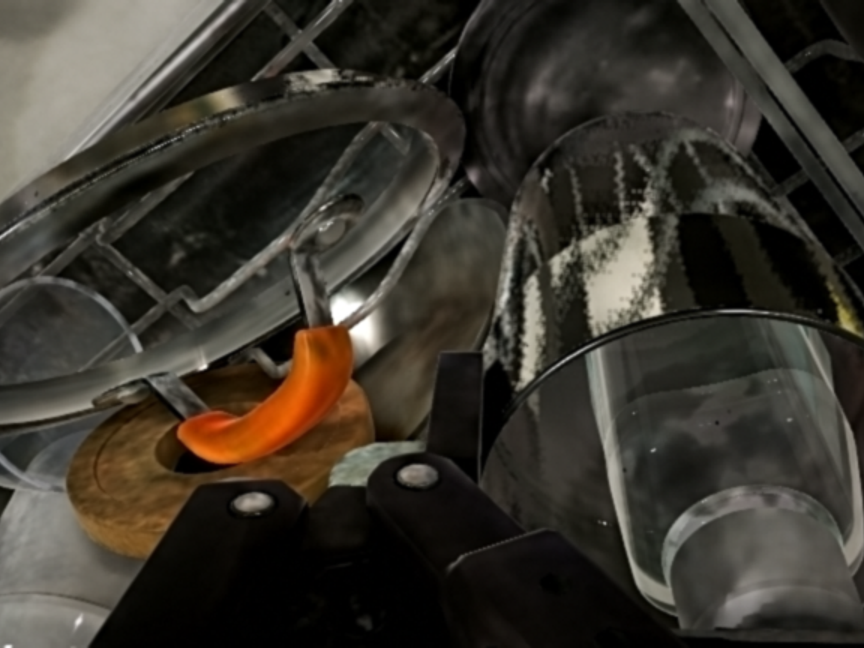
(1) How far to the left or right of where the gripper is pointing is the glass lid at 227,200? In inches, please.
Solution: Left 3.3 inches.
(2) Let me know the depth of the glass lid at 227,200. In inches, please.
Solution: 8.0 inches.
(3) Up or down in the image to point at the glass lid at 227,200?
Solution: Up.
